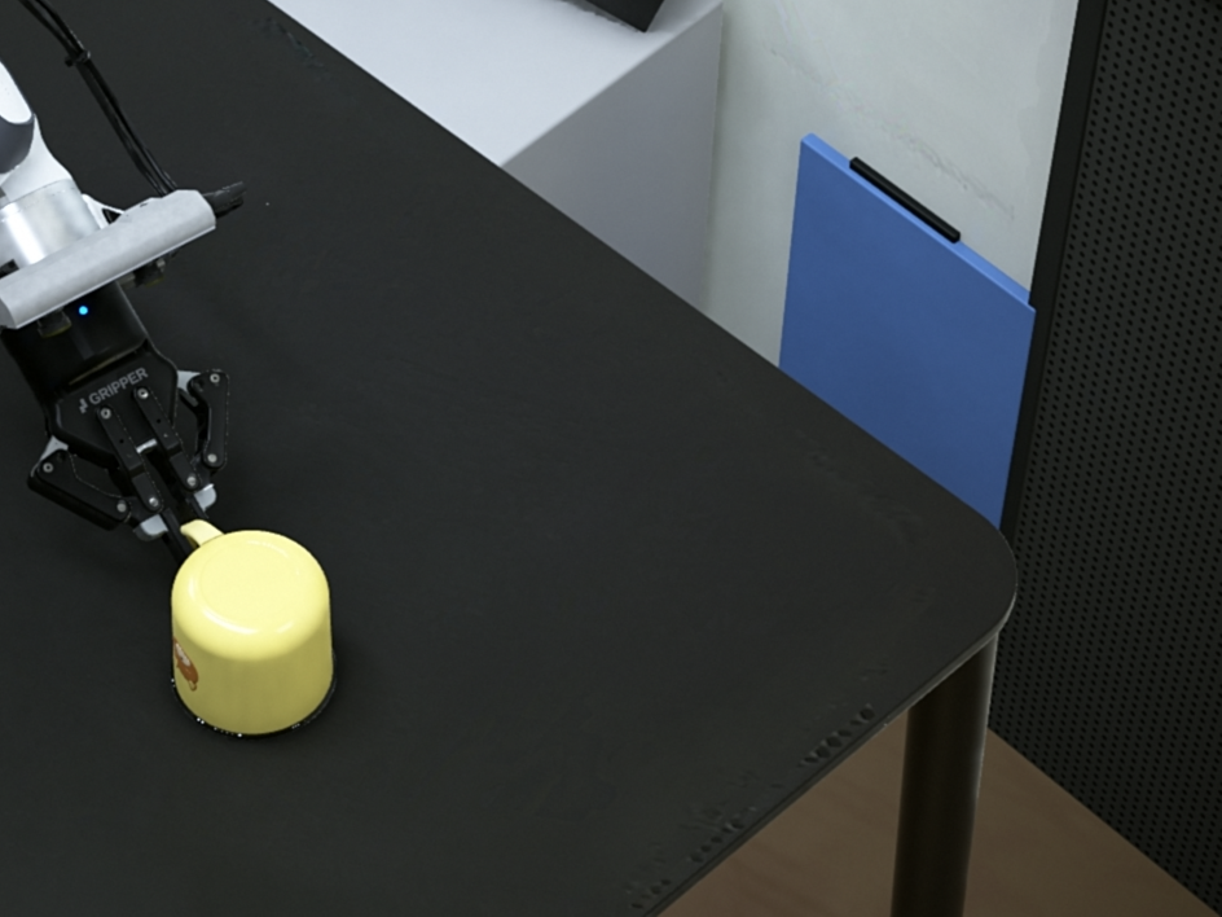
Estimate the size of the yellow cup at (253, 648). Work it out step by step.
Real size ≈ 11.8 cm
Endpoints: (251, 739), (257, 531)
Size in pixels = √((257 − 251)² + (739 − 531)²) = 208 px
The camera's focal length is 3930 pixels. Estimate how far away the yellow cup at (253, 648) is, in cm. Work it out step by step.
Distance = focal length × real size ÷ size in pixels = 3930 × 11.8 ÷ 208 = 223.0 cm
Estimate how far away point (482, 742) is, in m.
2.222
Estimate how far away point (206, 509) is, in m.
2.338
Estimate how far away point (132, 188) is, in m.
2.517
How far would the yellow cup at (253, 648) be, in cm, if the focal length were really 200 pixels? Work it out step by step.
Distance = focal length × real size ÷ size in pixels = 200 × 11.8 ÷ 208 = 11.3 cm
